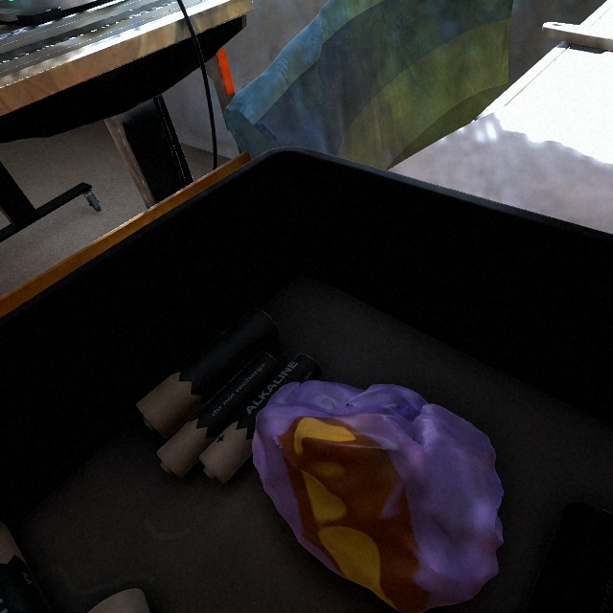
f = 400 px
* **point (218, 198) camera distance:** 0.132m.
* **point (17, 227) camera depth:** 1.571m.
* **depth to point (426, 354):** 0.134m.
